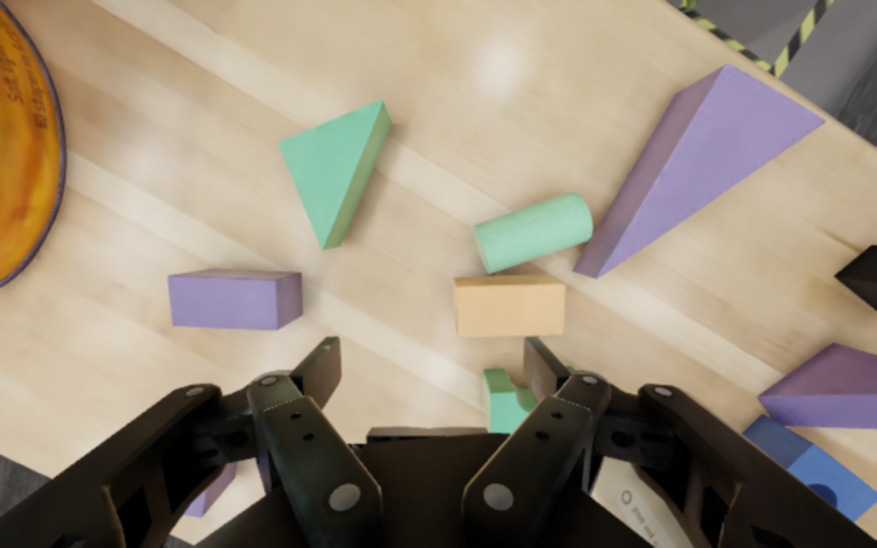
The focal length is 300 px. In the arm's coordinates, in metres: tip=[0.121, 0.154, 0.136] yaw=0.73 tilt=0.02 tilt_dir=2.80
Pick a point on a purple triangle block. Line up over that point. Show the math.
Purple triangle block: pixel (688, 171)
Going straight down, the gripper lands at: (436, 300)
Gap right in the image ≈ 0.162 m
Gap up in the image ≈ 0.095 m
Image right, in the arm's axes = (cos(yaw), sin(yaw)) = (cos(0.73), sin(0.73)) = (0.745, 0.667)
Image up, in the arm's axes = (-sin(yaw), cos(yaw)) = (-0.667, 0.745)
Move = gap right × image right + gap up × image up = 0.162 × (0.745, 0.667) + 0.095 × (-0.667, 0.745) = (0.057, 0.179) m
Target = tip + move = (0.121, 0.154) + (0.057, 0.179) = (0.178, 0.333) m
Length of the move = √(0.057² + 0.179²) = 0.188 m
Lined up before moving (within 0.02 m)? 0.188 ≥ 0.02, so no
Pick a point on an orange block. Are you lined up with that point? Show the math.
Orange block: pixel (540, 314)
Going straight down, the gripper lands at: (436, 300)
Gap right in the image ≈ 0.074 m
Gap up in the image ≈ 0.000 m
Image right, in the arm's axes = (cos(yaw), sin(yaw)) = (cos(0.73), sin(0.73)) = (0.745, 0.667)
Image up, in the arm's axes = (-sin(yaw), cos(yaw)) = (-0.667, 0.745)
Move = gap right × image right + gap up × image up = 0.074 × (0.745, 0.667) + 0.000 × (-0.667, 0.745) = (0.055, 0.049) m
Target = tip + move = (0.121, 0.154) + (0.055, 0.049) = (0.176, 0.203) m
Length of the move = √(0.055² + 0.049²) = 0.074 m
Lined up (within 0.02 m)? 0.074 ≥ 0.02, so no
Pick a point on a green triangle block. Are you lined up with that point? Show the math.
Green triangle block: pixel (322, 177)
Going straight down, the gripper lands at: (436, 300)
Gap right in the image ≈ -0.074 m
Gap up in the image ≈ 0.092 m
Image right, in the arm's axes = (cos(yaw), sin(yaw)) = (cos(0.73), sin(0.73)) = (0.745, 0.667)
Image up, in the arm's axes = (-sin(yaw), cos(yaw)) = (-0.667, 0.745)
Move = gap right × image right + gap up × image up = -0.074 × (0.745, 0.667) + 0.092 × (-0.667, 0.745) = (-0.116, 0.019) m
Target = tip + move = (0.121, 0.154) + (-0.116, 0.019) = (0.005, 0.173) m
Length of the move = √((-0.116)² + 0.019²) = 0.118 m
Lined up (within 0.02 m)? 0.118 ≥ 0.02, so no
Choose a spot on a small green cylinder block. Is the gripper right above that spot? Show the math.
Small green cylinder block: pixel (524, 241)
Going straight down, the gripper lands at: (436, 300)
Gap right in the image ≈ 0.060 m
Gap up in the image ≈ 0.050 m
Image right, in the arm's axes = (cos(yaw), sin(yaw)) = (cos(0.73), sin(0.73)) = (0.745, 0.667)
Image up, in the arm's axes = (-sin(yaw), cos(yaw)) = (-0.667, 0.745)
Move = gap right × image right + gap up × image up = 0.060 × (0.745, 0.667) + 0.050 × (-0.667, 0.745) = (0.011, 0.077) m
Target = tip + move = (0.121, 0.154) + (0.011, 0.077) = (0.132, 0.231) m
Length of the move = √(0.011² + 0.077²) = 0.078 m
Lined up (within 0.02 m)? 0.078 ≥ 0.02, so no
